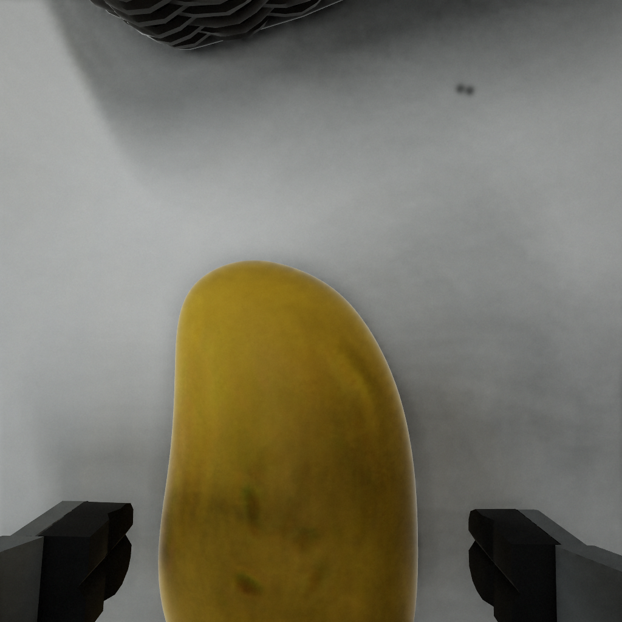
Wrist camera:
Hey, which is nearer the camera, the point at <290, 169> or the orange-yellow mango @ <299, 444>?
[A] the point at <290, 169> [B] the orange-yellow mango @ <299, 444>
B
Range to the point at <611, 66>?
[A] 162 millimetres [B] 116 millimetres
B
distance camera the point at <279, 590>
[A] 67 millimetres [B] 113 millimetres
A
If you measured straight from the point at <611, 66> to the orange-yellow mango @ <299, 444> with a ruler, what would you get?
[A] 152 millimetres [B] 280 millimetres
A
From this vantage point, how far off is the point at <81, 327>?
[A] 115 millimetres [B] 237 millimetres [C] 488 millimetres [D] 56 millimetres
A
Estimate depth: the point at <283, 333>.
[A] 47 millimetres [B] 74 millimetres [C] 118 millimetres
B
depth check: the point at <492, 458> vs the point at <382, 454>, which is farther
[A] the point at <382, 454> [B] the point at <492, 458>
B
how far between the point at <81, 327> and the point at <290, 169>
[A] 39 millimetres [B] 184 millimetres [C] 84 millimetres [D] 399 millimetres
C
